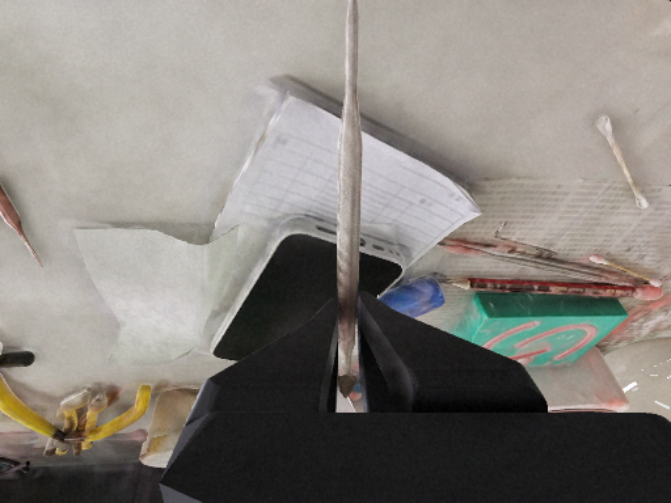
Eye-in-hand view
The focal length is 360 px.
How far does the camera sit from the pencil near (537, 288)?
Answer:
23.4 cm
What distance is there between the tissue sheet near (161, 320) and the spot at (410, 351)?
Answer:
19.8 cm
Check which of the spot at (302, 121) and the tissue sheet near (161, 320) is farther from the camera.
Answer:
the tissue sheet near (161, 320)
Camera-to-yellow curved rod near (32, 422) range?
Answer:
30.3 cm
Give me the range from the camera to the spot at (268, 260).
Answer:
17.8 cm
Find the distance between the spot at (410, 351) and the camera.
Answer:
6.3 cm
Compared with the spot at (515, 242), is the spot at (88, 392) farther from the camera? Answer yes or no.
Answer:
yes
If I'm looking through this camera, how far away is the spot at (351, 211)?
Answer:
9.7 cm
